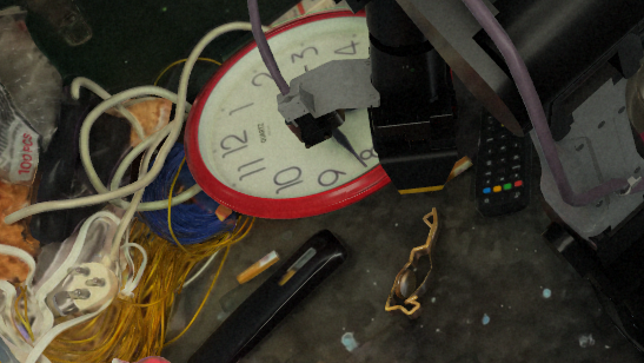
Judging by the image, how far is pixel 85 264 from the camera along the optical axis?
1.269 meters

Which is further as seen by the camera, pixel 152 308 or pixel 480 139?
pixel 152 308

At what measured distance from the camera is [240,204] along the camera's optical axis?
122.7 cm

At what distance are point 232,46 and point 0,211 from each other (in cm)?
30.1

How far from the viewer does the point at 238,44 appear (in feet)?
4.655

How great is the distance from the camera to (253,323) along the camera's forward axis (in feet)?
3.938

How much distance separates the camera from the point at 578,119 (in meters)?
0.722

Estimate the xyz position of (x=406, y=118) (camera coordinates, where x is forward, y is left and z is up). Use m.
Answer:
(0.994, -0.063, 0.047)

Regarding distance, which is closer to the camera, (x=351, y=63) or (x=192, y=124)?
(x=351, y=63)

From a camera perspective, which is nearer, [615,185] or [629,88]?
[615,185]

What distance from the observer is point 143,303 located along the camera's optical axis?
1270mm

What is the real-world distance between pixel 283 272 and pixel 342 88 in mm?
259

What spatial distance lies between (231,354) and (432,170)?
29.1 cm

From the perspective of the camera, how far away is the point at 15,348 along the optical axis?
1.294 m

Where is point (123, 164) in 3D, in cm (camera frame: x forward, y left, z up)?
(134.2, 20.0, 1.7)

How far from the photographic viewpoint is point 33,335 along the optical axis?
1.276 meters

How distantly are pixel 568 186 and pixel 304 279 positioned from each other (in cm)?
52.6
